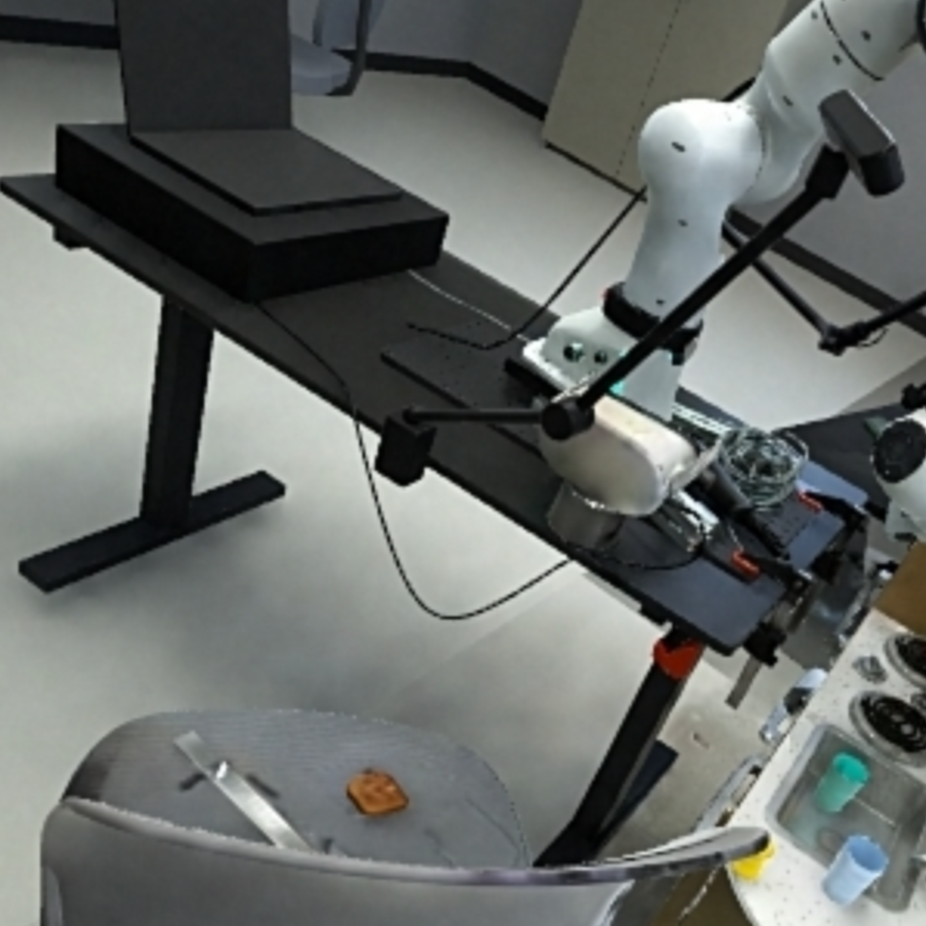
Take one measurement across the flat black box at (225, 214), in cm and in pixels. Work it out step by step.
Actual size ≈ 52.2 cm
Opposite edges: (96, 212), (448, 218)
Size in the image = sqrt((448 - 96)^2 + (218 - 212)^2) = 352 px
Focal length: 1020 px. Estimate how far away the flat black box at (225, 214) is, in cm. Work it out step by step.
Distance = focal length * actual size / size in the image = 1020 * 52.2 / 352 = 151.3 cm
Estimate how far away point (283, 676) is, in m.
1.86
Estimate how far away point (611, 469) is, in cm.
114.2
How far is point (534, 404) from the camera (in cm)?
140.7
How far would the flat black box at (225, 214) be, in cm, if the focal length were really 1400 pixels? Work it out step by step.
Distance = focal length * actual size / size in the image = 1400 * 52.2 / 352 = 207.6 cm
